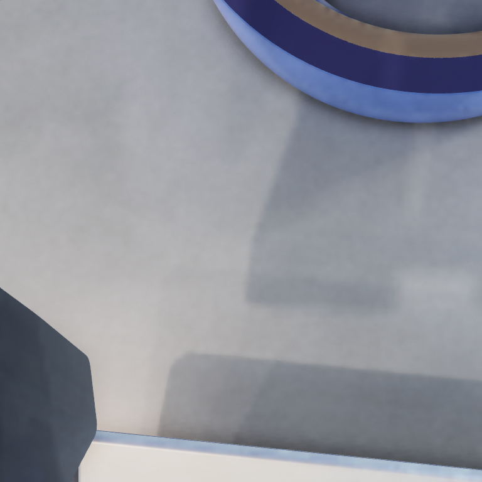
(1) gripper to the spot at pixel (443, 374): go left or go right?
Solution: right
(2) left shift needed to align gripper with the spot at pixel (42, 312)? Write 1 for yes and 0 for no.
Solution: 1
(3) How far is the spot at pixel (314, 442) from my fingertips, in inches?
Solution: 1.9 inches
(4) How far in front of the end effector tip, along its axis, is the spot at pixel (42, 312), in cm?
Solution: 4.6 centimeters
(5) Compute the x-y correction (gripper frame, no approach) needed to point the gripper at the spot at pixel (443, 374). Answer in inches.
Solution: 1.1 inches to the right and 0.8 inches down
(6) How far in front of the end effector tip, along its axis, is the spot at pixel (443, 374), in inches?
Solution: 1.6 inches
